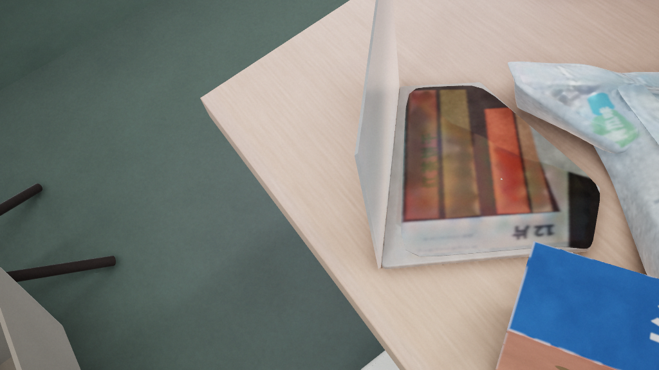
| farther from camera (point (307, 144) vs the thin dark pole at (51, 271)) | thin dark pole at (51, 271) |
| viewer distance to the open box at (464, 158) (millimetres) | 427 |
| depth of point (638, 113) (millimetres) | 388 |
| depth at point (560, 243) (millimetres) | 380 |
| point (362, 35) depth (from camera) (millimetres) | 521 |
